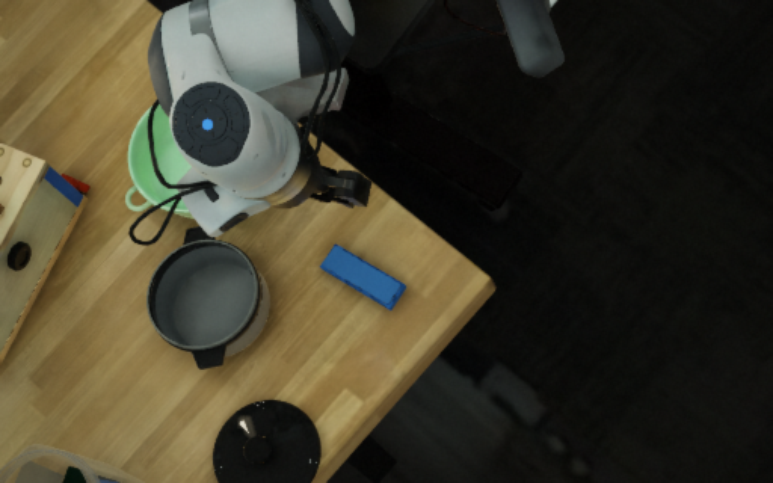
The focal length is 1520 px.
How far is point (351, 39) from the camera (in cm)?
134.8
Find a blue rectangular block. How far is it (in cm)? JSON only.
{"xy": [361, 270], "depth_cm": 166.5}
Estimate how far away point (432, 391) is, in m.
2.41
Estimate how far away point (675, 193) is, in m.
2.43
